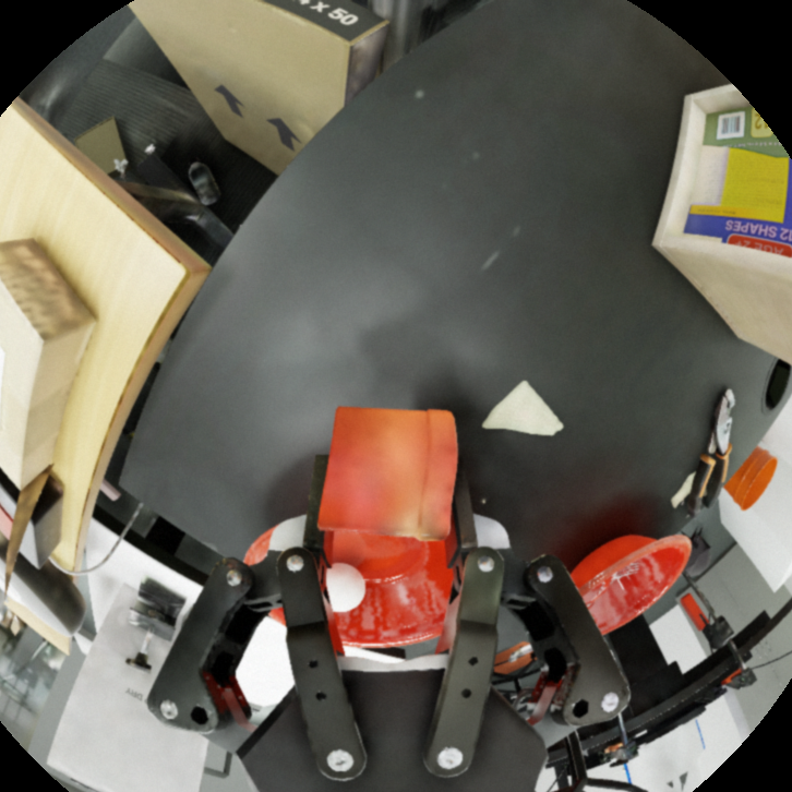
Operator: Can you tell which is nearer the fingertips, the small brown cardboard box located at (x=14, y=334) or the pliers?
Robot: The small brown cardboard box
